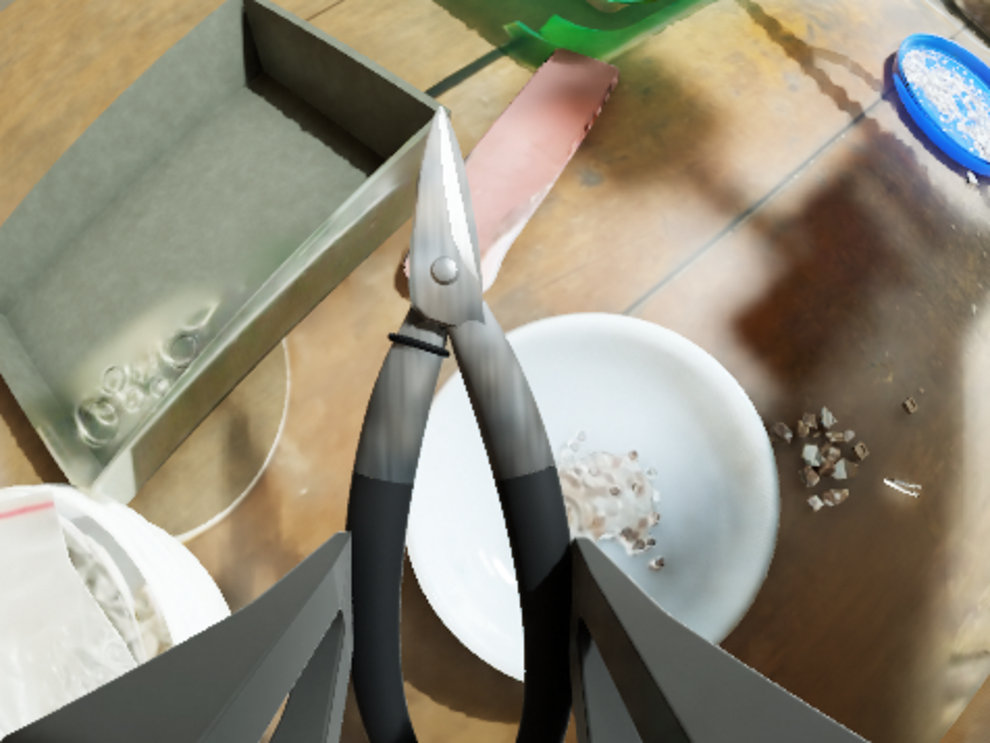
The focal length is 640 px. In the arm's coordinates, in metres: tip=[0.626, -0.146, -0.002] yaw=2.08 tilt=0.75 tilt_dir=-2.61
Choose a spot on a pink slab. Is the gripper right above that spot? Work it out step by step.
Pink slab: pixel (523, 161)
Where the gripper would land: (468, 562)
Offset right in the picture: about 0.016 m
Offset up in the picture: about 0.131 m
Picture right, in the arm's axes = (cos(yaw), sin(yaw)) = (cos(2.08), sin(2.08)) = (-0.487, 0.873)
Picture up, in the arm's axes = (-sin(yaw), cos(yaw)) = (-0.873, -0.487)
Move = offset right * picture right + offset up * picture up = 0.016 * (-0.487, 0.873) + 0.131 * (-0.873, -0.487) = (-0.122, -0.050) m
Goal = tip + move = (0.626, -0.146) + (-0.122, -0.050) = (0.504, -0.196) m
Length of the move = sqrt((-0.122)^2 + (-0.050)^2) = 0.132 m
Lined up (within 0.02 m)? 0.132 >= 0.02, so no
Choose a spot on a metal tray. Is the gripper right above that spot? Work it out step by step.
Metal tray: pixel (258, 155)
Where the gripper would land: (468, 562)
Offset right in the picture: about -0.081 m
Offset up in the picture: about 0.140 m
Picture right, in the arm's axes = (cos(yaw), sin(yaw)) = (cos(2.08), sin(2.08)) = (-0.487, 0.873)
Picture up, in the arm's axes = (-sin(yaw), cos(yaw)) = (-0.873, -0.487)
Move = offset right * picture right + offset up * picture up = -0.081 * (-0.487, 0.873) + 0.140 * (-0.873, -0.487) = (-0.083, -0.139) m
Goal = tip + move = (0.626, -0.146) + (-0.083, -0.139) = (0.543, -0.285) m
Length of the move = sqrt((-0.083)^2 + (-0.139)^2) = 0.162 m
Lined up (within 0.02 m)? 0.162 >= 0.02, so no
